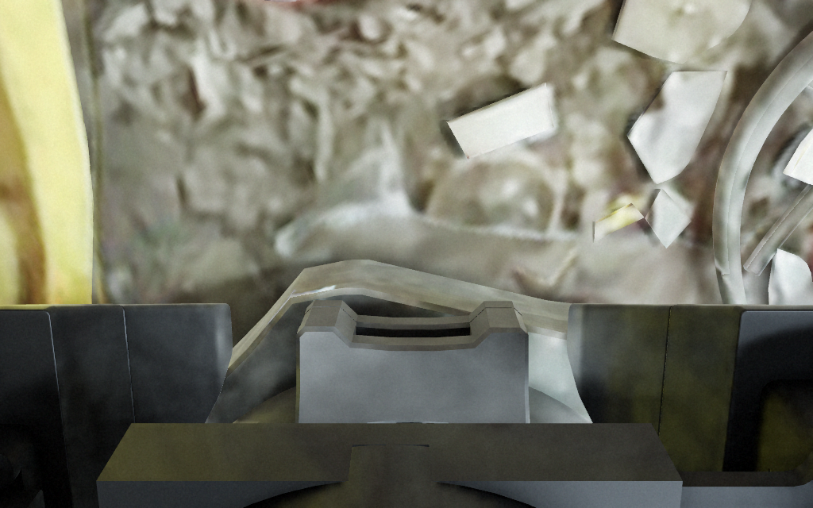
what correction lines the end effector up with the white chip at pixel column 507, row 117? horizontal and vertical 2.6 centimeters to the right; 3.3 centimeters up
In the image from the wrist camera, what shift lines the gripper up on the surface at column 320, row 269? 1.9 centimeters to the left; 0.1 centimeters up
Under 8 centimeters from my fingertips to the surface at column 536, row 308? Yes
